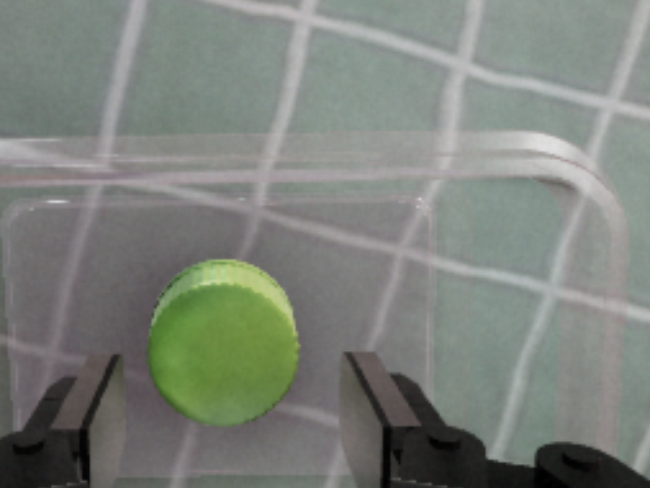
depth from camera for the surface at [610, 168]
Tell me briefly. I'd estimate 7in.
Okay, how far behind the surface at [93, 381] does the surface at [55, 55] sit? Tell me briefly. Estimated 1in.
How much distance separates the camera from the surface at [576, 116]? Tell me briefly. 7in from the camera.
If I'm looking through this camera, how far away is the surface at [363, 78]? Tell me briefly. Roughly 7in from the viewpoint.
How far is the surface at [55, 55] away from the surface at [363, 78]? Tell me briefly. approx 3in
